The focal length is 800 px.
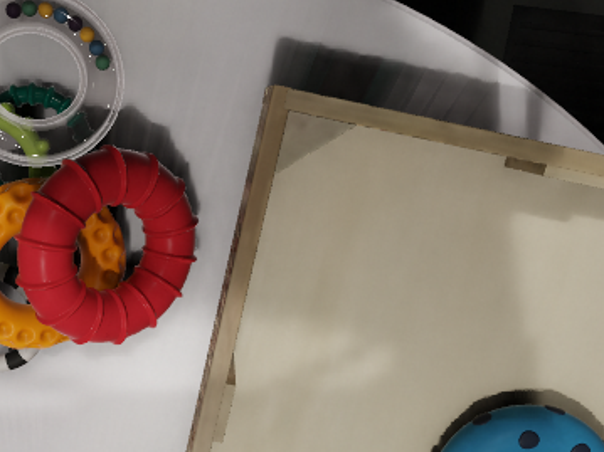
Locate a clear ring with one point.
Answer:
(26, 136)

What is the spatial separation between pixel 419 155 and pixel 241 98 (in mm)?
92

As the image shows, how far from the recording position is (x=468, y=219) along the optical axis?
0.420m

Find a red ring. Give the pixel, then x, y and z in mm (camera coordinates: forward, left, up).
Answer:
(47, 229), at (335, 109, -1)

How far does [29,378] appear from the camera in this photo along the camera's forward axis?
16.28 inches

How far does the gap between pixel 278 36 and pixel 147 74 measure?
6.6cm

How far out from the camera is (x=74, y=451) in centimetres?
42.2

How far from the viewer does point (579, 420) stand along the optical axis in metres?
0.425

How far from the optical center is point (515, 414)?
16.47 inches

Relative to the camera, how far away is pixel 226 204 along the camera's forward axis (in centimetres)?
41.0

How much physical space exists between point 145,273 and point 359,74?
0.142 meters

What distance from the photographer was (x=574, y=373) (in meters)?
0.439

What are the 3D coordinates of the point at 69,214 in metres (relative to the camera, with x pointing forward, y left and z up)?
(0.337, 0.100, 0.006)

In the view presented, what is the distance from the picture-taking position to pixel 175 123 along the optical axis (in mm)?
401

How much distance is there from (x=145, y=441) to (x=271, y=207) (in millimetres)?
147

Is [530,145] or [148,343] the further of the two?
[148,343]

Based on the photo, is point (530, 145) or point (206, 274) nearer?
point (530, 145)

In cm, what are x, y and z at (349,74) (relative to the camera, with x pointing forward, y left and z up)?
(40.6, -2.1, 7.3)
